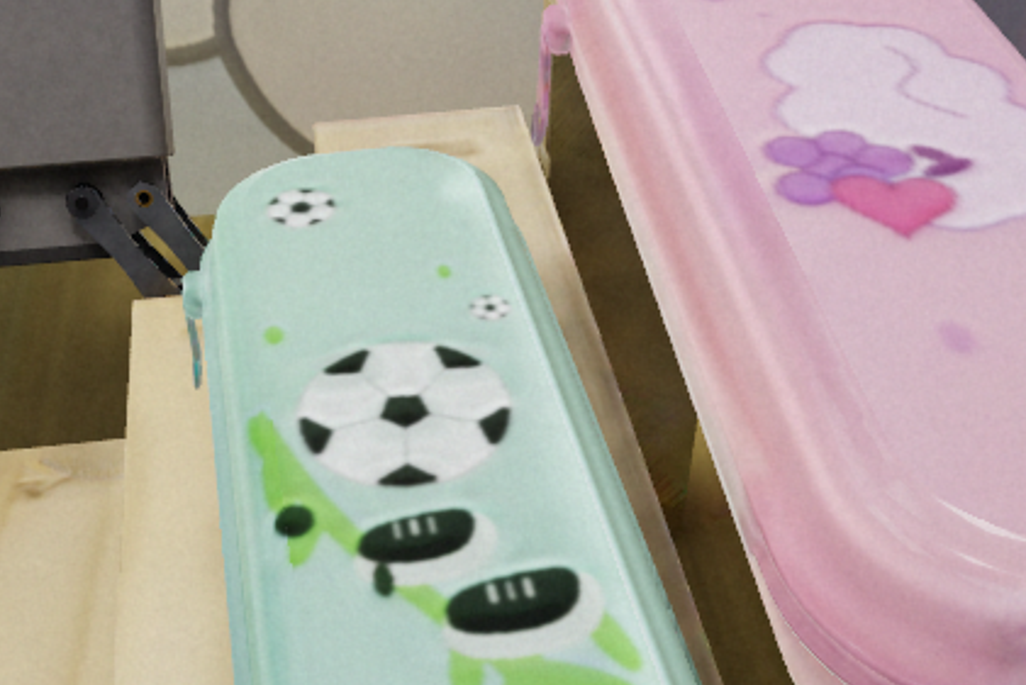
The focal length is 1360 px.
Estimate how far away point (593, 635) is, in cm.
21.6
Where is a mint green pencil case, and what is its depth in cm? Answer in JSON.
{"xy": [447, 481], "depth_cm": 24.1}
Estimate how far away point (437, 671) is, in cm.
21.1
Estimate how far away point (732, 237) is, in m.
0.200
